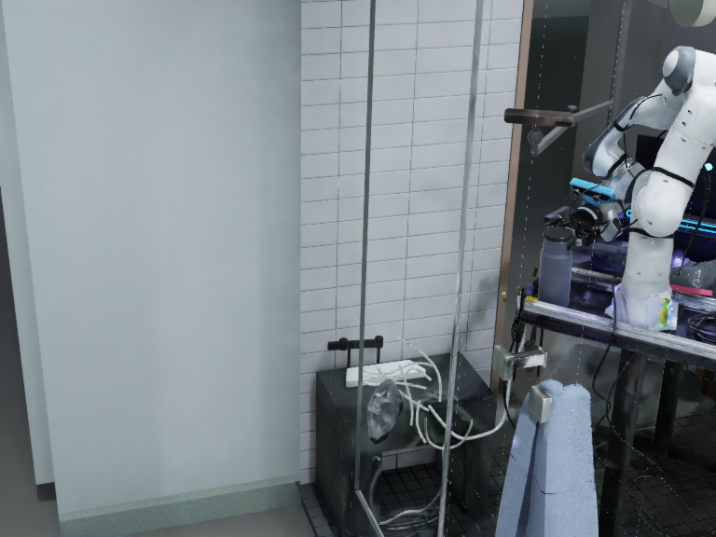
Compared to the crumpled grey pouch at 378,424, how much farther from the lens is the surface at 323,481? Give it in cm.
Roughly 49 cm.
Compared to the water bottle at 560,265, how much farther from the lens is the surface at 178,430? Give it in cm.
Roughly 69 cm.
how far away is the surface at 17,201 from the camera in this shot
Give it in cm.
I'd estimate 331 cm.
